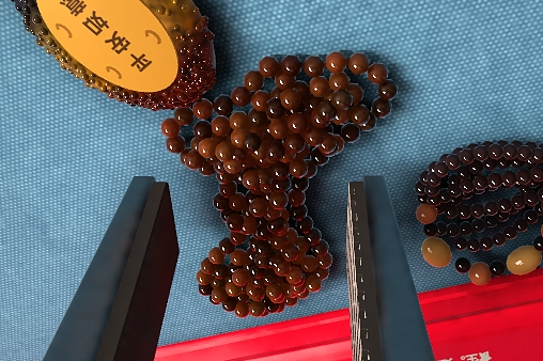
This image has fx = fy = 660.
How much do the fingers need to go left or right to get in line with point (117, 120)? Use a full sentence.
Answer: The left/right displacement of point (117, 120) relative to the tool tip is 3.0 cm left.
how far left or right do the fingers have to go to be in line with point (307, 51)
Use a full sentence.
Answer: The horizontal offset in the image from the tool tip to point (307, 51) is 1.0 cm right.
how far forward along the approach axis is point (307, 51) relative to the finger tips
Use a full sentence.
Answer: For the fingertips to be even with point (307, 51), the arm must advance 0.6 cm.
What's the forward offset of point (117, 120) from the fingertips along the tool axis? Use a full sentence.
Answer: The along-axis distance from the fingertips to point (117, 120) works out to 0.8 cm.
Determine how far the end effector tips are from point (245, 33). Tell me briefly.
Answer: The separation between the fingertips and point (245, 33) measures 4.0 cm.
